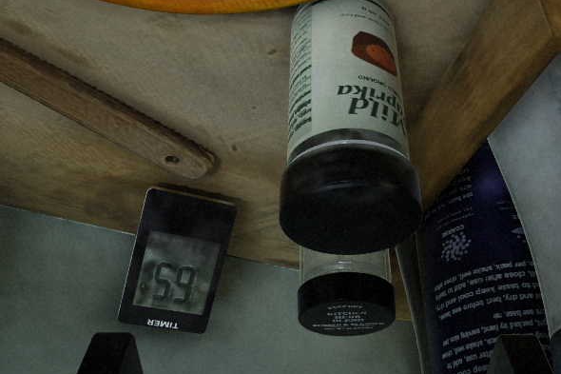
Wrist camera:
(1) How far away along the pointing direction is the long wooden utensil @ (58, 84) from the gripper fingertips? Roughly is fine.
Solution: About 0.18 m.
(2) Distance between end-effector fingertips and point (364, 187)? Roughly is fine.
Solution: About 0.07 m.
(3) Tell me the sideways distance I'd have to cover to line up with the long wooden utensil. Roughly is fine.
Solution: 0.12 m left.
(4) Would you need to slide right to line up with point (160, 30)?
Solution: No.
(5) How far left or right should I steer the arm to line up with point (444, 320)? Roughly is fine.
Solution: 0.07 m right.
